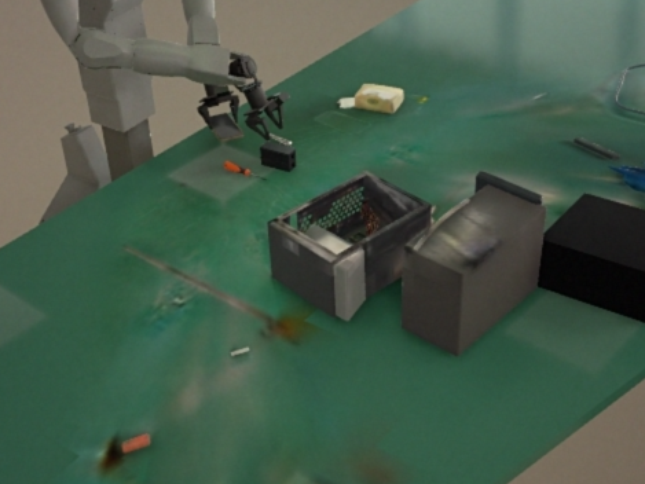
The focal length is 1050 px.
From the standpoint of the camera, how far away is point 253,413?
2.34 metres

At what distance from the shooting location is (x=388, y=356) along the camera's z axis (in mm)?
2475

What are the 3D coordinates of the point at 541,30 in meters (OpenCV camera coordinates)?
(0.815, -0.788, 3.950)

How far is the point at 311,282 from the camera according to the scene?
261.2cm

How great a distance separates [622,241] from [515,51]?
56.00 inches

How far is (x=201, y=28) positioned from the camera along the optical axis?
3.35 metres

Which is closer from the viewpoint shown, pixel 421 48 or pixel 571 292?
pixel 571 292

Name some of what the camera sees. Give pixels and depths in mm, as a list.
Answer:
- black box (598, 231): 2606 mm
- open dark box (297, 259): 2618 mm

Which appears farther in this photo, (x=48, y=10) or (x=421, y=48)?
(x=421, y=48)

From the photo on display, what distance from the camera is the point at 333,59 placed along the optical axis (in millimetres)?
3835

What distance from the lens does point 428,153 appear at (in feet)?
10.65

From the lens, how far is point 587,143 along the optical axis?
10.566 feet

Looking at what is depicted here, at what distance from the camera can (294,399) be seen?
7.768ft

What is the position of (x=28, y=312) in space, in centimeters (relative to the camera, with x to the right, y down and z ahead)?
(-75.9, 18.3, 267.2)

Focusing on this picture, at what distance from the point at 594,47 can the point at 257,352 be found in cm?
197.6

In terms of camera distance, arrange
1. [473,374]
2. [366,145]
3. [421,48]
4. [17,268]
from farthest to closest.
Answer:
[421,48]
[366,145]
[17,268]
[473,374]

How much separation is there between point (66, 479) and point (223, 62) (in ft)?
4.43

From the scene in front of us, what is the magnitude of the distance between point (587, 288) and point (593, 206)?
238 millimetres
